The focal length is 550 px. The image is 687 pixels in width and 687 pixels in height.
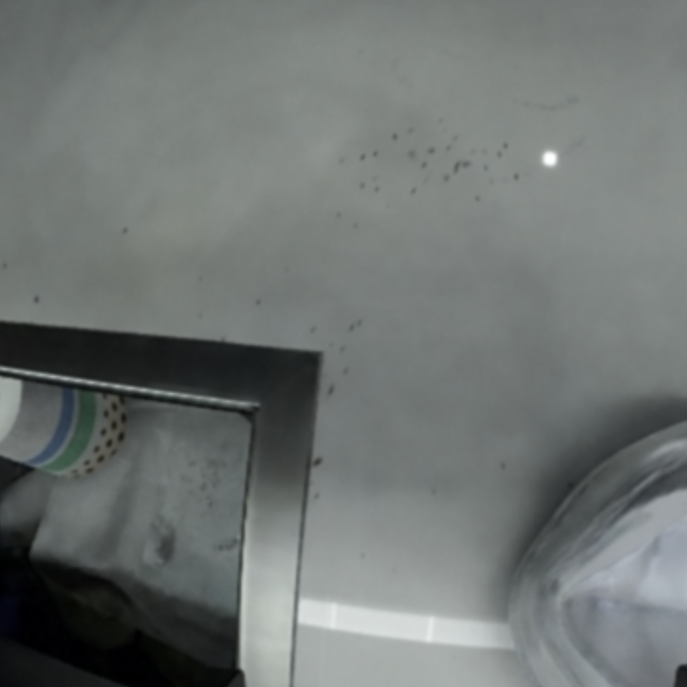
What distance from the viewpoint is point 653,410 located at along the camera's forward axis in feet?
0.438

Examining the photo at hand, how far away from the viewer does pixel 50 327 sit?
0.564 feet

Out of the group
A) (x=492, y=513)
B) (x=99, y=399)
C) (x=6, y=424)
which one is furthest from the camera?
(x=99, y=399)

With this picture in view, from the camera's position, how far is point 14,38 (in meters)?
0.207

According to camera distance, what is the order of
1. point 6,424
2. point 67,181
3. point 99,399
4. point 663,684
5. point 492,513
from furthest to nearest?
point 99,399 → point 6,424 → point 67,181 → point 492,513 → point 663,684

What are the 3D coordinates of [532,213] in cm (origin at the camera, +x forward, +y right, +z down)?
(14.8, 5.3, -3.8)

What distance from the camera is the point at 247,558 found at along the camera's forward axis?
14.7cm

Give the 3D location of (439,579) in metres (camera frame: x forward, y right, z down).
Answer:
(0.138, 0.025, 0.065)

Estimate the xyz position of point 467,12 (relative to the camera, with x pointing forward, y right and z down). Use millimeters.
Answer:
(163, 38, -116)

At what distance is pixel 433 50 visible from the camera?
0.163 m

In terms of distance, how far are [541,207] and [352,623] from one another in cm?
13.2

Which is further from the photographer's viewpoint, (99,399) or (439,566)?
(99,399)

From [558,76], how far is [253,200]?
10.5 centimetres

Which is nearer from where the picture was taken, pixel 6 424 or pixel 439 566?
pixel 439 566

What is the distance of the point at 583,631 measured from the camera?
0.359ft

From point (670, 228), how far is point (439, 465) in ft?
0.325

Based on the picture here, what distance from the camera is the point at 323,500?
14.7 centimetres

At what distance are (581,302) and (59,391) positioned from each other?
0.940ft

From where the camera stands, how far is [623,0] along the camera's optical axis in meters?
0.154

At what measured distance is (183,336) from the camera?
16.2cm

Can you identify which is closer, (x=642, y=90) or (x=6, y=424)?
(x=642, y=90)

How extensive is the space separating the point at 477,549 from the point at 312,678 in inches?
2.50

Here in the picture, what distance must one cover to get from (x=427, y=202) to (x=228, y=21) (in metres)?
0.110
